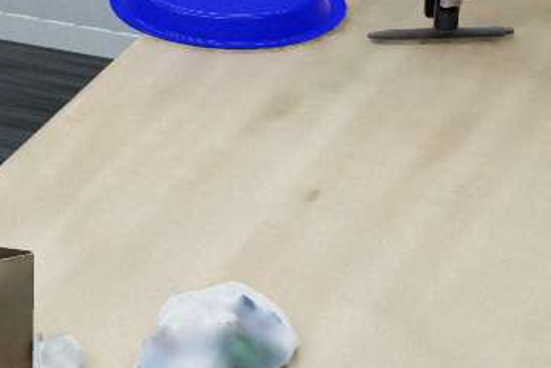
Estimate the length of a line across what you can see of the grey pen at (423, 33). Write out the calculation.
Real size ≈ 13.8 cm
Edges: (367, 35), (513, 31)
Size in the image = √((513 − 367)² + (35 − 31)²) = 146 px
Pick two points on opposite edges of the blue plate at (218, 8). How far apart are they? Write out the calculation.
Real size ≈ 22.2 cm
Edges: (109, 0), (343, 0)
Size in the image = 343 − 109 = 234 px
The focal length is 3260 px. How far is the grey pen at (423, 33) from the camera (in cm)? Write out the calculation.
Depth = focal length × real size ÷ size in the image = 3260 × 13.8 ÷ 146 = 308.1 cm
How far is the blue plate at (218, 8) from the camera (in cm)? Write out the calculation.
Depth = focal length × real size ÷ size in the image = 3260 × 22.2 ÷ 234 = 309.3 cm
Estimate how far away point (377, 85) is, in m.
2.905
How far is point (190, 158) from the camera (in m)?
2.754
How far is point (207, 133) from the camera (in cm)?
280.1
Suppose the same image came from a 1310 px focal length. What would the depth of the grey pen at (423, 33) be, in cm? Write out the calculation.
Depth = focal length × real size ÷ size in the image = 1310 × 13.8 ÷ 146 = 123.8 cm
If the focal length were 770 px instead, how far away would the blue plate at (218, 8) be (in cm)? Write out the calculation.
Depth = focal length × real size ÷ size in the image = 770 × 22.2 ÷ 234 = 73.1 cm
